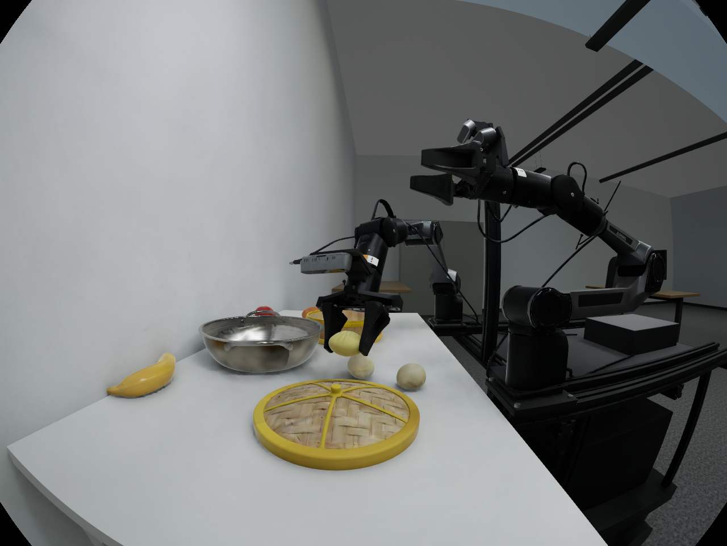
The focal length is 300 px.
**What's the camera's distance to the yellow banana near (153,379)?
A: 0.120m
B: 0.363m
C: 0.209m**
B: 0.363m

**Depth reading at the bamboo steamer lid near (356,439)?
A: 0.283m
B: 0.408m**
A: 0.283m

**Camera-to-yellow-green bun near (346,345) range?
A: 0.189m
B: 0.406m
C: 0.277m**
B: 0.406m

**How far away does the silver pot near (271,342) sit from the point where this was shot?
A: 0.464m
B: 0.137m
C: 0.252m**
A: 0.464m

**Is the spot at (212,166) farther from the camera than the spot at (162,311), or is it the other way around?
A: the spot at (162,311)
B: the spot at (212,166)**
B: the spot at (212,166)

